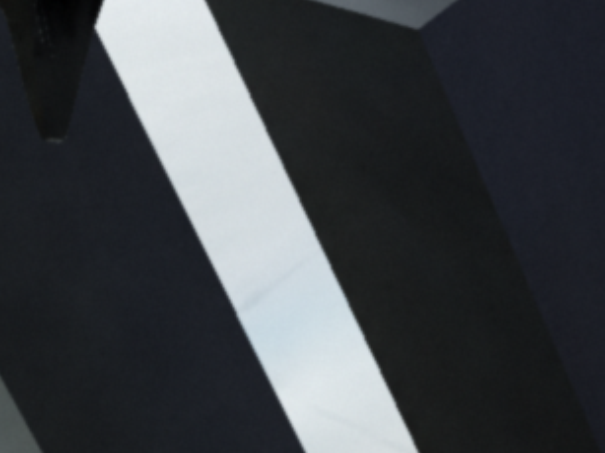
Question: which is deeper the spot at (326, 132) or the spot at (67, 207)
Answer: the spot at (67, 207)

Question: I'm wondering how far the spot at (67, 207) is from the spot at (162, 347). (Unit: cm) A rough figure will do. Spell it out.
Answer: eleven centimetres

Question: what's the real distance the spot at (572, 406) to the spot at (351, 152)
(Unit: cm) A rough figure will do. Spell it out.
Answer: twelve centimetres

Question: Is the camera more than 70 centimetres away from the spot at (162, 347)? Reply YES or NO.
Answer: YES

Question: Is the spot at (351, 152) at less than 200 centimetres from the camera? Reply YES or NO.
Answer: YES

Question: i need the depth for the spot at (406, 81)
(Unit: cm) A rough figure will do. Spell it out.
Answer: one hundred one centimetres

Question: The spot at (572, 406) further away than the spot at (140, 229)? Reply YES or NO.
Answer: NO

